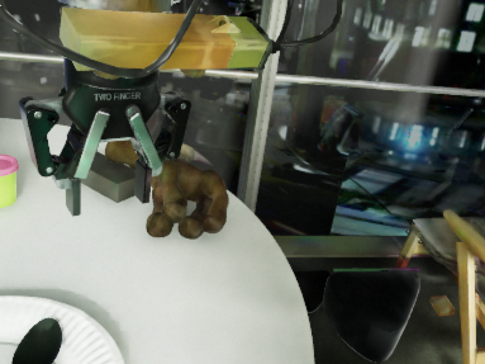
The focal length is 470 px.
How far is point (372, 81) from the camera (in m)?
2.150
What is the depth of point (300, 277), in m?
2.208
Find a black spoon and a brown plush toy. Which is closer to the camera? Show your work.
Black spoon: at (43, 331), depth ≈ 41.1 cm
Brown plush toy: at (210, 185), depth ≈ 62.7 cm
Comparison: 41.1 < 62.7
Answer: black spoon
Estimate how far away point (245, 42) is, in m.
0.321
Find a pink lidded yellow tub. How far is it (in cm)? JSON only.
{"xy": [5, 193], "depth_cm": 58.5}
